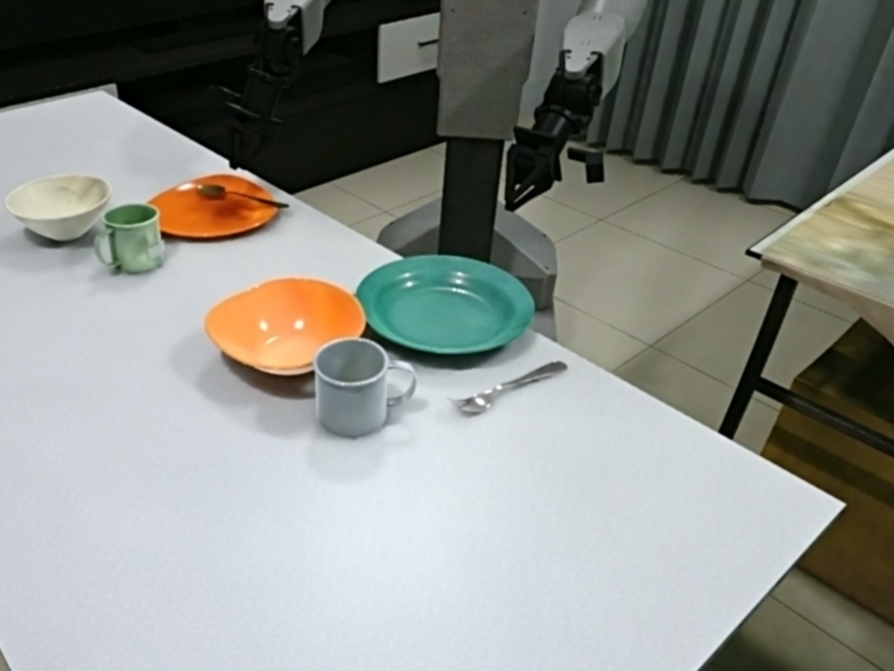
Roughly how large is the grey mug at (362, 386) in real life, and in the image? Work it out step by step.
Real span ≈ 12.0 cm
Opposite edges: (316, 390), (416, 382)
Apparent span = √((416 - 316)² + (390 - 382)²) = 100 px
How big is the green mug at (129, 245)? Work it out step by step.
Real span ≈ 11.4 cm
Opposite edges: (129, 203), (129, 272)
Apparent span = 272 - 203 = 69 px
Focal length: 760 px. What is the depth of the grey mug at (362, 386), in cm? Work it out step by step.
Distance from the camera = focal length · real span / apparent span = 760 · 12.0 / 100 = 91.2 cm
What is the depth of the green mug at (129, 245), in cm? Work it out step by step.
Distance from the camera = focal length · real span / apparent span = 760 · 11.4 / 69 = 125.6 cm
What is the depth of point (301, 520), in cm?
78.9
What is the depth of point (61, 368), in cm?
99.7
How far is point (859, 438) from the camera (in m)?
1.30
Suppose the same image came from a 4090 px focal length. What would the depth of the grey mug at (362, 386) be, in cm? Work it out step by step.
Distance from the camera = focal length · real span / apparent span = 4090 · 12.0 / 100 = 490.8 cm
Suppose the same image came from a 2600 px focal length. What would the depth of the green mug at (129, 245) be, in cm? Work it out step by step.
Distance from the camera = focal length · real span / apparent span = 2600 · 11.4 / 69 = 429.6 cm
